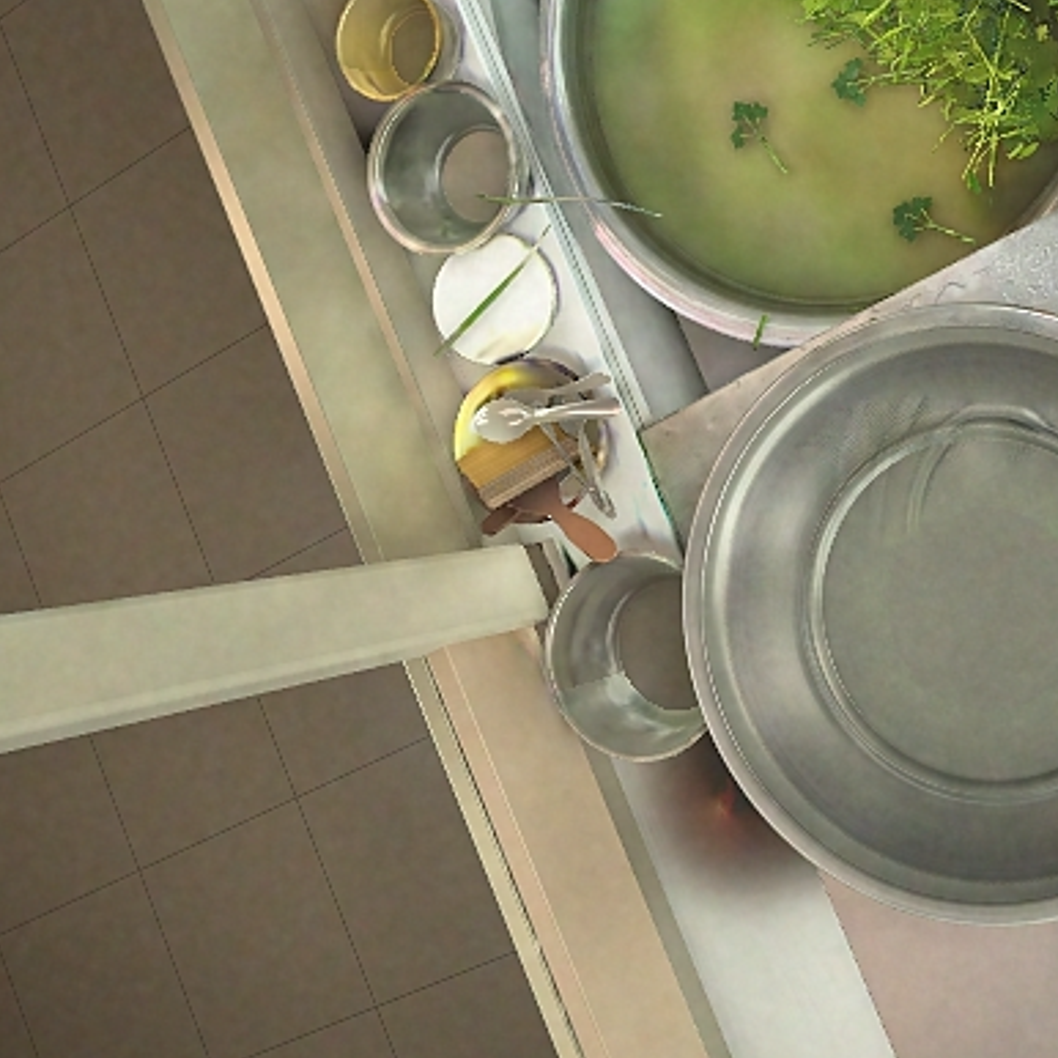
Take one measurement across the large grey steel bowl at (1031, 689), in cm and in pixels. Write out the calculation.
Physical size ≈ 53.7 cm
Opposite edges: (985, 302), (985, 926)
Size in pixels = 926 − 302 = 624 px
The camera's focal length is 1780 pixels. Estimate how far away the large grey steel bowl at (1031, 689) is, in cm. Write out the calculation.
Distance from the camera = focal length × physical size ÷ size in pixels = 1780 × 53.7 ÷ 624 = 153.2 cm
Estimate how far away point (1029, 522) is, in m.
1.571
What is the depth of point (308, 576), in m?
1.518
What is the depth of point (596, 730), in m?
1.821
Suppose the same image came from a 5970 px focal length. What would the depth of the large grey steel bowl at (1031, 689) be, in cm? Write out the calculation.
Distance from the camera = focal length × physical size ÷ size in pixels = 5970 × 53.7 ÷ 624 = 513.8 cm
